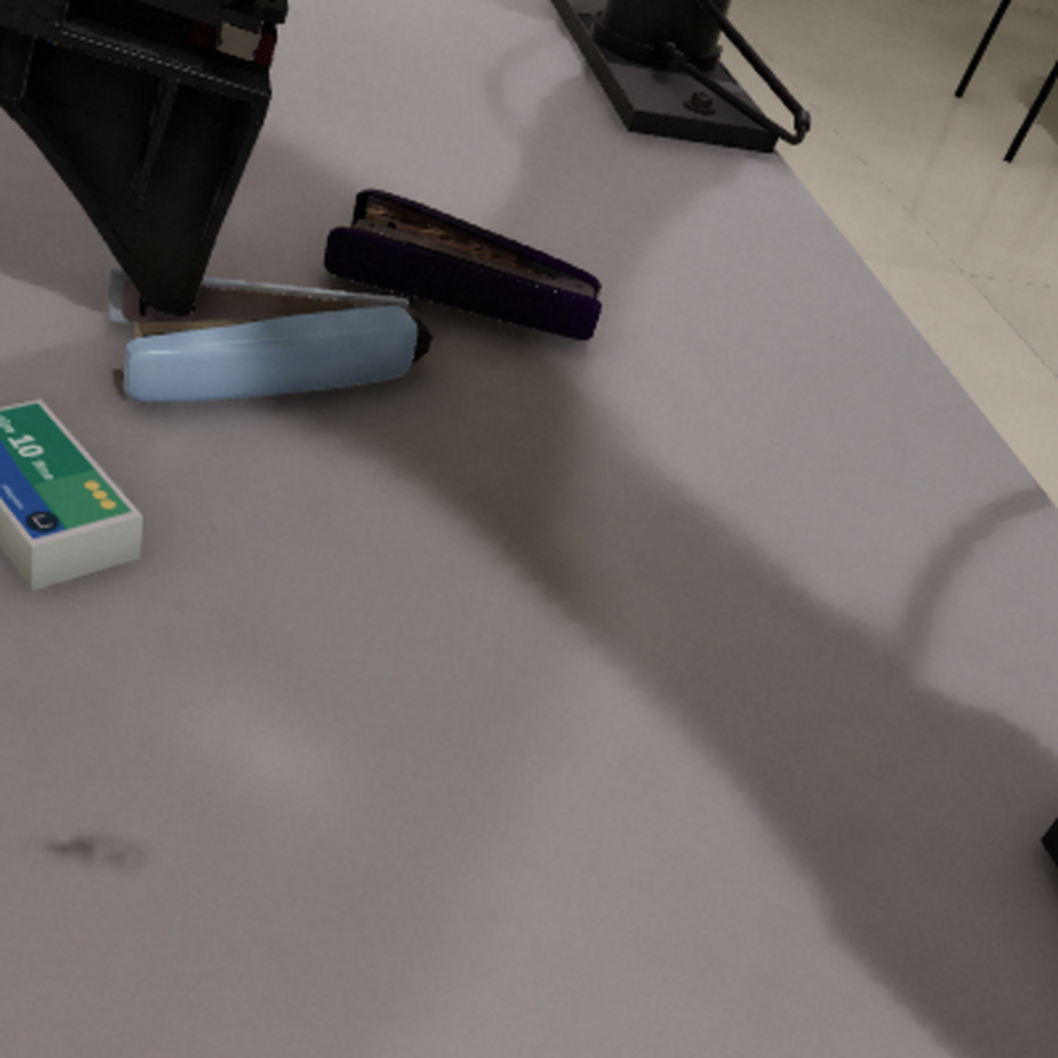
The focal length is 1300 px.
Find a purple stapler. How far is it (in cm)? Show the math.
Position in the image: (465, 275)
Edge pixels: (333, 226), (598, 297)
Span in the image = √((598 − 333)² + (297 − 226)²) = 274 px
Actual span ≈ 9.1 cm
Distance from the camera = focal length × actual span ÷ span in the image = 1300 × 9.1 ÷ 274 = 43.2 cm
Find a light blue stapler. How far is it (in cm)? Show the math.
Position in the image: (273, 328)
Edge pixels: (134, 335), (411, 364)
Span in the image = √((411 − 134)² + (364 − 335)²) = 279 px
Actual span ≈ 8.3 cm
Distance from the camera = focal length × actual span ÷ span in the image = 1300 × 8.3 ÷ 279 = 38.7 cm
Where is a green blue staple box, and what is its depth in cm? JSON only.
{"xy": [46, 521], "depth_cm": 29.5}
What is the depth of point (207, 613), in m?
0.302
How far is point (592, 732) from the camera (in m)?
0.296
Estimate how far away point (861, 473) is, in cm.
40.9
